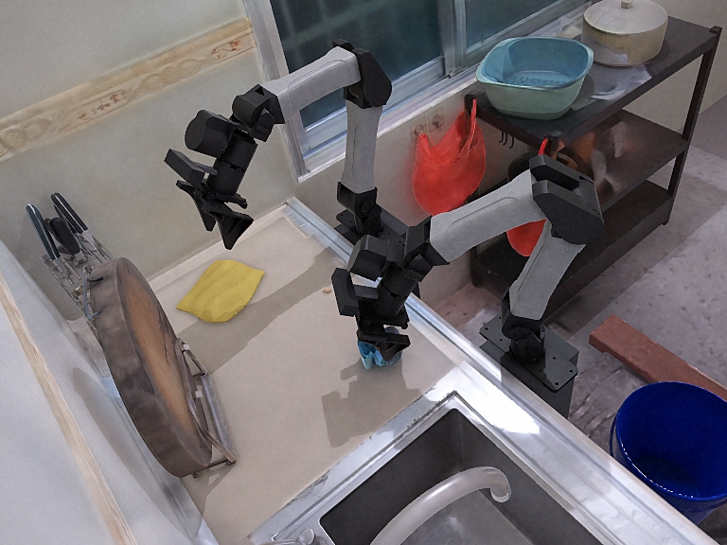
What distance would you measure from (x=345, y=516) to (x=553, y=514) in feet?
1.16

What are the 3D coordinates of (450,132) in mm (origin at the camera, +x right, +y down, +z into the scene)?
(262, -423, 1835)

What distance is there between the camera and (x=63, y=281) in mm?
1159

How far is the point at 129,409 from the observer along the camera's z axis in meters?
0.84

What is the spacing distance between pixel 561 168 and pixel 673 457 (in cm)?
122.0

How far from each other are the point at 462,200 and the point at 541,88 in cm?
41.1

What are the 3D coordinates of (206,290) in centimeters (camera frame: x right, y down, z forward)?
(-34.5, 4.1, 137.4)

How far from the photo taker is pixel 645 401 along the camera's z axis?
1.56 metres

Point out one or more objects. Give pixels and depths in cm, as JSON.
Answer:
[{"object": "red plastic bag", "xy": [433, 175], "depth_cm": 176.2}, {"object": "round brown chopping board", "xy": [126, 325], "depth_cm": 85.5}, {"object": "light blue plastic basin", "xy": [530, 80], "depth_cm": 179.1}, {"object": "yellow cleaning cloth", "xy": [231, 290], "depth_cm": 136.8}, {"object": "black handled knife", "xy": [53, 254], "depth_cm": 113.7}]

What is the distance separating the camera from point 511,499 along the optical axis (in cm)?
111.6

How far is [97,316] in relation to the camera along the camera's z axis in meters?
0.86

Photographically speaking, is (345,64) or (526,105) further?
(526,105)

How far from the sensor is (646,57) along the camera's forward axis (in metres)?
1.75

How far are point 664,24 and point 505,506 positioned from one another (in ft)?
4.67

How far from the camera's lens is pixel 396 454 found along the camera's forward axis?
3.488 ft

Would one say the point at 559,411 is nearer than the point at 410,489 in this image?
No

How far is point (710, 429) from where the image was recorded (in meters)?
1.54

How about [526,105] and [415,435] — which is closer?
[415,435]
